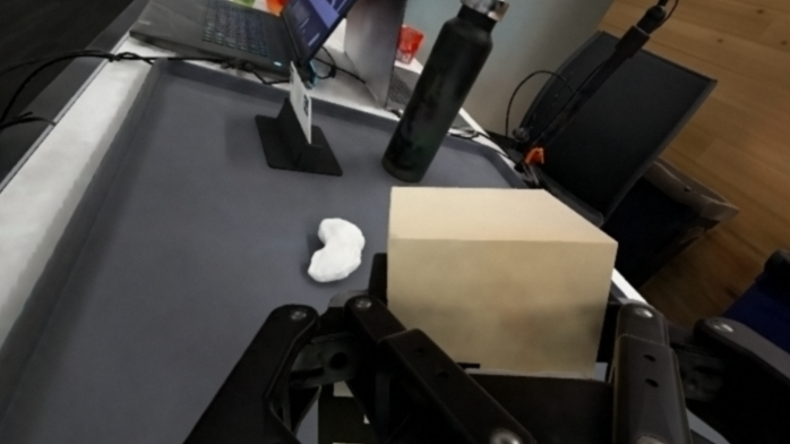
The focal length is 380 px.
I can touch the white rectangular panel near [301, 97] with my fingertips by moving 15.0 centimeters to the left, 6.1 centimeters up and 33.4 centimeters forward.
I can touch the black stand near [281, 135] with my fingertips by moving 19.3 centimeters to the left, 0.9 centimeters up and 38.1 centimeters forward.
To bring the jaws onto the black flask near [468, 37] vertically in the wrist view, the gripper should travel 13.2 centimeters up.
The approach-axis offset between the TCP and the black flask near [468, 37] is 35.1 centimeters.
